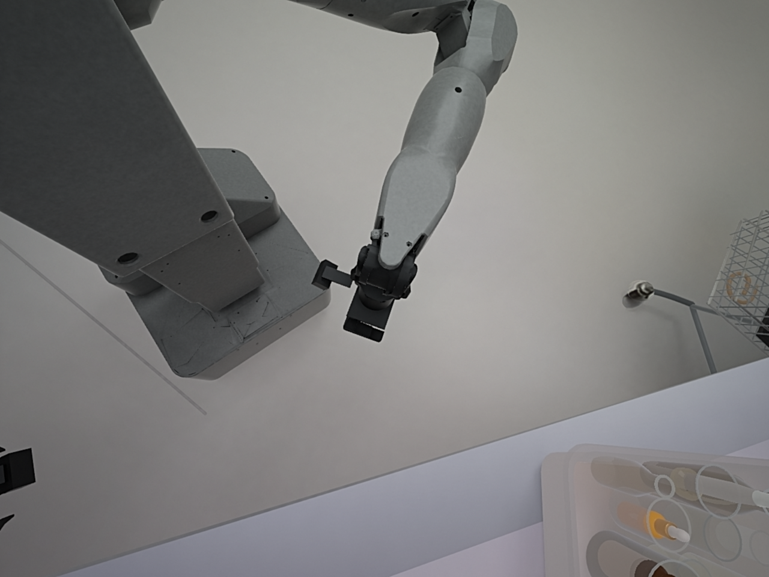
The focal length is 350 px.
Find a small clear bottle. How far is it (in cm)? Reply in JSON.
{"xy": [610, 470], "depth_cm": 44.0}
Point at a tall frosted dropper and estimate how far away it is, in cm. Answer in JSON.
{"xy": [745, 496], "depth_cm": 36.3}
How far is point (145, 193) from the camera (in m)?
0.406
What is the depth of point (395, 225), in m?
0.424
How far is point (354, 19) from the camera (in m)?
0.465
